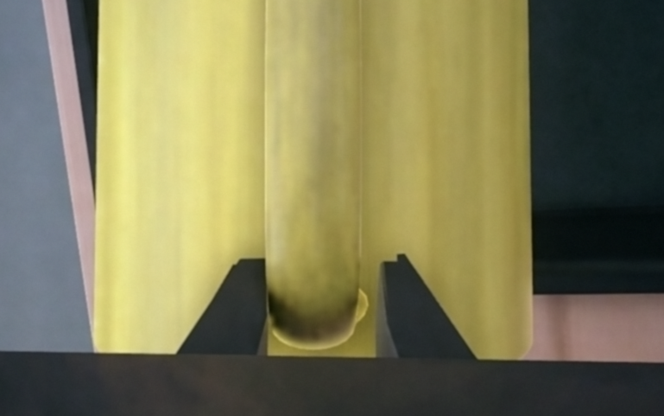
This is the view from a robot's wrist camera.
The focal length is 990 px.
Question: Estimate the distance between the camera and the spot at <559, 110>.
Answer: 30.1 centimetres

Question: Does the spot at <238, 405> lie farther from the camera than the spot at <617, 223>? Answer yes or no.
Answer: no

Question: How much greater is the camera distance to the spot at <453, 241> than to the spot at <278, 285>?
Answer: 3.9 centimetres

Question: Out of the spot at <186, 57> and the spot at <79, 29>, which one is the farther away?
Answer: the spot at <79, 29>

